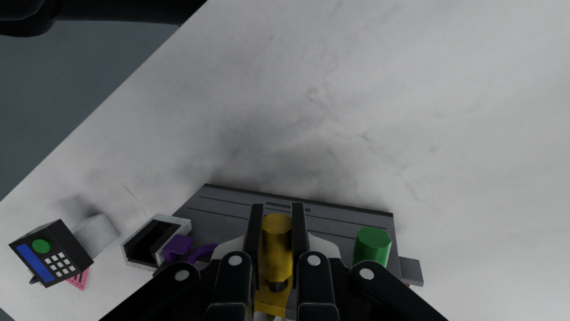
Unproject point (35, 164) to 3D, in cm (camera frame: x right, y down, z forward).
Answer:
(-127.0, 1.8, 146.6)

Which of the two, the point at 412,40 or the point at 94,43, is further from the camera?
the point at 94,43

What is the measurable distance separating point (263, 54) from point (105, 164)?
7.79 inches

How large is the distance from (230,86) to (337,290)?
164mm

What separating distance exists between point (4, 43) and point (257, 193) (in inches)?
62.21

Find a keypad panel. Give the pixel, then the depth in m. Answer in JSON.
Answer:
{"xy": [50, 247], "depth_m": 0.259}

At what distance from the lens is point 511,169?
0.19m

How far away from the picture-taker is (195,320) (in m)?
0.10

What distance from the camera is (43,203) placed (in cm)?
33.6

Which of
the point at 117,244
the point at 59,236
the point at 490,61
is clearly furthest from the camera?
the point at 117,244

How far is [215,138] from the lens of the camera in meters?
0.24

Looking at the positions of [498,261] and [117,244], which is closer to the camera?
[498,261]

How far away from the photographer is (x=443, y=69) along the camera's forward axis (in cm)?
17.6

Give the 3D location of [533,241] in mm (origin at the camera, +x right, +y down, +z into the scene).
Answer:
(177, 57, 205)

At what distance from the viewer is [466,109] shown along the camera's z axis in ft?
0.60

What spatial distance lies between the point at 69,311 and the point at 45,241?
0.833 ft

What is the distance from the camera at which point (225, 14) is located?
19.6cm

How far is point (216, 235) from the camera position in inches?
7.64
